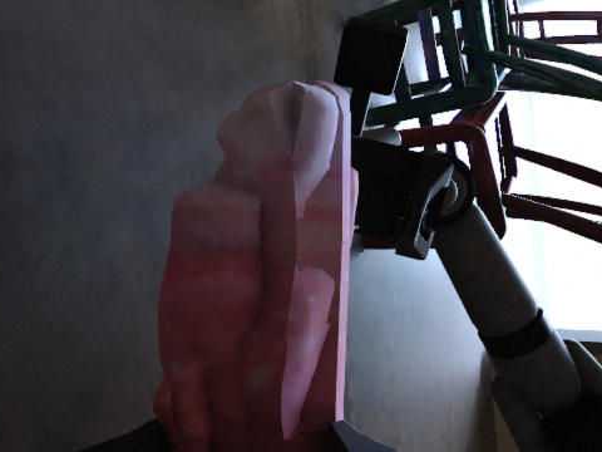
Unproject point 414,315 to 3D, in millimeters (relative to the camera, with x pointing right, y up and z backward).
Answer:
(347, -275, -1630)

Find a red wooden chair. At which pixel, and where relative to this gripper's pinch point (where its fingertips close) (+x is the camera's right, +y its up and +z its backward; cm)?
(485, 128), offset (39.5, 26.8, -91.6)

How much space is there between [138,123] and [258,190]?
0.565 meters

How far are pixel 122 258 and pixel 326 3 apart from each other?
0.826 m

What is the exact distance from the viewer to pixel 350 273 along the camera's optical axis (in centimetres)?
122.9

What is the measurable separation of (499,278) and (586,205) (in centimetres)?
93.5

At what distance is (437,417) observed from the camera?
1782mm

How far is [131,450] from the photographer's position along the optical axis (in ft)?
0.416

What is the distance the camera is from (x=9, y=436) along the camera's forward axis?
1.648ft

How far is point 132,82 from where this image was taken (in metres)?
0.667

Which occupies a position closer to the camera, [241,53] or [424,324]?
[241,53]

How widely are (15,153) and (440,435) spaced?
1687 mm

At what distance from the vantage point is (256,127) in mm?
150

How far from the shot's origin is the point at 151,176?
2.254 ft

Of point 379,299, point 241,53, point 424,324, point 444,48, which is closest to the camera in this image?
point 241,53

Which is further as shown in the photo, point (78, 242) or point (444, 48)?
point (444, 48)

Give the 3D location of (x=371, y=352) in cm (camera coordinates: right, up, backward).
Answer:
(17.5, -31.2, -131.6)

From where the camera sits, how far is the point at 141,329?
657mm

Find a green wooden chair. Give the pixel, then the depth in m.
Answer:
(491, 53), 1.173 m
